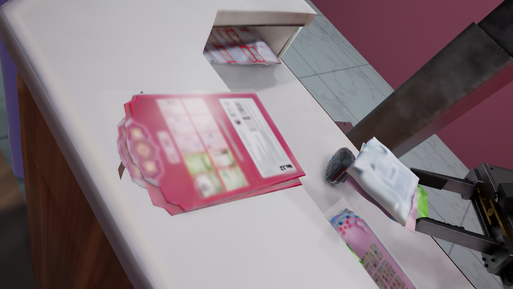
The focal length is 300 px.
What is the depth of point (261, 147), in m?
0.353
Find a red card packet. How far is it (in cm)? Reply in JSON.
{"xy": [171, 147], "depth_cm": 29.1}
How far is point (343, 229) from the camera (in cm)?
52.5
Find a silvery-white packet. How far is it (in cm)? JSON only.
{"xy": [377, 163], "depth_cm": 35.4}
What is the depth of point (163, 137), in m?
0.293
